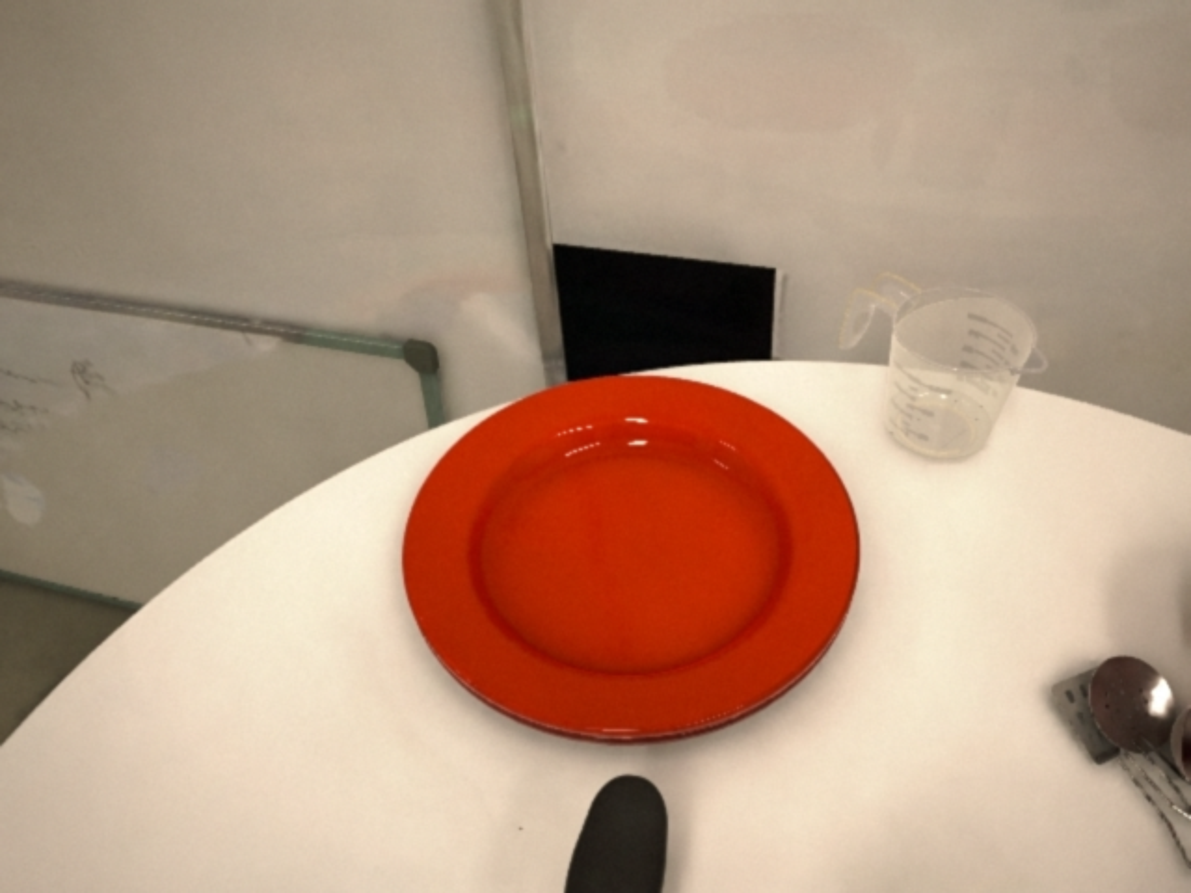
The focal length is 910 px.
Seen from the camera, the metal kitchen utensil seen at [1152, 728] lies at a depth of 0.445 metres.
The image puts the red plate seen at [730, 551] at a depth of 0.526 metres.
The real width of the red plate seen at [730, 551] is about 0.254 metres.
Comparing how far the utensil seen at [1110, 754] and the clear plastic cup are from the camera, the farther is the clear plastic cup.
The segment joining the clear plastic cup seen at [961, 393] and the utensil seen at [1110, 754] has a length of 0.205 metres.
